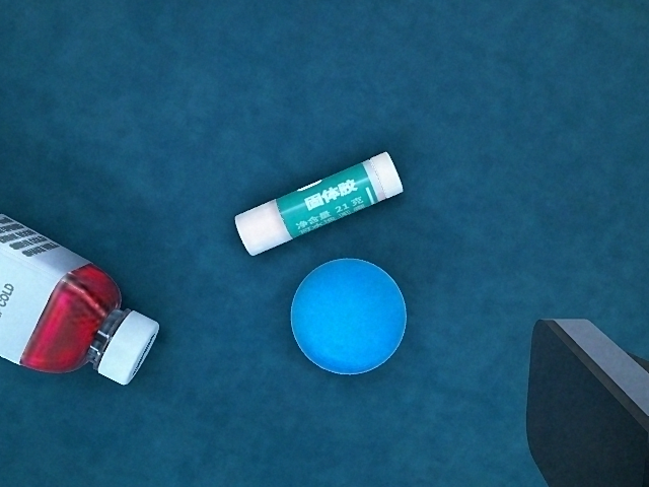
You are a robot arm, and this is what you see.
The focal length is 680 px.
<question>Do we move right or left to line up with point (x=451, y=29)?
A: right
B: left</question>
<answer>A</answer>
<question>left/right distance from the fingertips to the blue ball near (x=353, y=332)
A: 1.0 inches to the right
B: 1.0 inches to the left</question>
<answer>A</answer>
<question>How far from the tips of my gripper is the glue stick near (x=310, y=207)?
A: 4.8 inches
B: 7.2 inches
C: 10.8 inches</question>
<answer>C</answer>
<question>Self-check: in my camera frame, up or down to aim at point (x=451, y=29)?
A: up
B: down</question>
<answer>A</answer>
<question>How far laterally do the gripper fingers have to travel to be aligned with point (x=490, y=208)?
A: 4.3 inches to the left
B: 4.3 inches to the right</question>
<answer>B</answer>
<question>Distance the end effector must still advance to draw level with point (x=490, y=208)?
A: 7.3 inches
B: 4.5 inches
C: 11.6 inches
D: 2.8 inches</question>
<answer>C</answer>
<question>Would the gripper still be short of point (x=451, y=29) after advancing 20 inches in the direction it points?
A: No
B: Yes</question>
<answer>A</answer>
